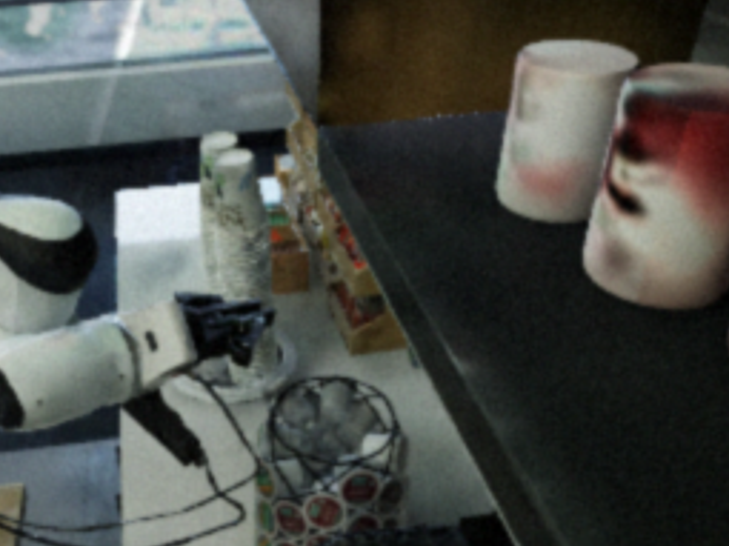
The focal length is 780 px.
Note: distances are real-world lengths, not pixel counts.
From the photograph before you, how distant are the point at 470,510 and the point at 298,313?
54.0cm

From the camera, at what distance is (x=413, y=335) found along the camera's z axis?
1.679 ft

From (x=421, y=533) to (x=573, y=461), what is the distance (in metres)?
0.39

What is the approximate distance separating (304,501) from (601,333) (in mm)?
547

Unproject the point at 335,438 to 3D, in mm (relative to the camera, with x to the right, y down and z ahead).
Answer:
(-47, 215, 1019)

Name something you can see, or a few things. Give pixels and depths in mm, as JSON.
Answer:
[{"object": "mug", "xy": [687, 184], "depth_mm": 453}]

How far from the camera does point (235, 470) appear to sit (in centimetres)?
120.4

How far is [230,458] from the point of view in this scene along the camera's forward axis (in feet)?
4.01

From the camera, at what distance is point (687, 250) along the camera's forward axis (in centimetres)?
47.4

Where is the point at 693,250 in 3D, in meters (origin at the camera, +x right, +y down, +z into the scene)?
(0.174, -0.013, 0.474)

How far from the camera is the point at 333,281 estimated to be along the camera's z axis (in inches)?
61.75

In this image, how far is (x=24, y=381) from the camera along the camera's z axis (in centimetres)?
63.7

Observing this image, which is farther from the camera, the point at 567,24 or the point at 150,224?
the point at 150,224

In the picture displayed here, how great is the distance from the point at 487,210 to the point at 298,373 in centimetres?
87.5

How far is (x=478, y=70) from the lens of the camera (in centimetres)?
72.8

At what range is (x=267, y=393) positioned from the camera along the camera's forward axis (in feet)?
4.38
